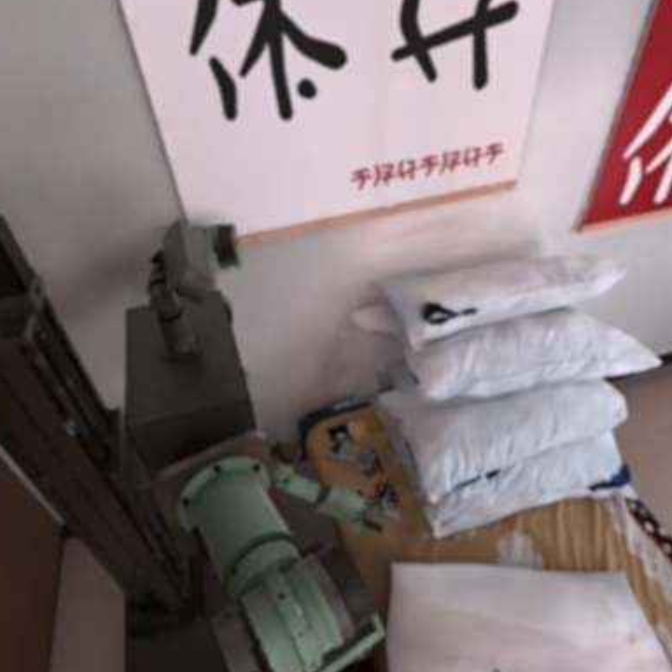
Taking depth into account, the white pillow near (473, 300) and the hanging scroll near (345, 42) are 673 mm apart.
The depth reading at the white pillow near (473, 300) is 1240 mm.
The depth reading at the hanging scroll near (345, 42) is 965 mm.
